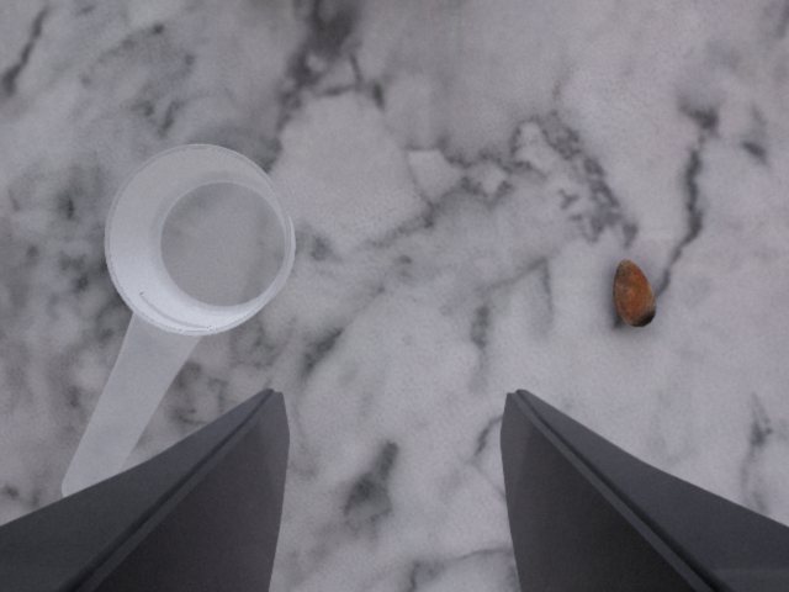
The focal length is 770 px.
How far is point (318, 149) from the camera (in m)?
0.241
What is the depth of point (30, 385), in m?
0.236
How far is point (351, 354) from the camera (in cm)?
24.5
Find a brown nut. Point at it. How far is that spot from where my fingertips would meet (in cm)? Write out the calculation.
Where the fingertips would meet: at (394, 411), depth ≈ 11.0 cm
Brown nut: at (640, 292), depth ≈ 24.4 cm
Ahead = object depth - fingertip depth = 24.4 - 11.0 = 13.4 cm
Right of the fingertips ≈ 7.8 cm
Down from the fingertips ≈ -1.7 cm
Distance = sqrt(ahead^2 + right^2 + down^2) = sqrt(13.4^2 + 7.8^2 + (-1.7)^2) = 15.6 cm
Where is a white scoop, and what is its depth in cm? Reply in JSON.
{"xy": [208, 246], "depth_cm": 23.8}
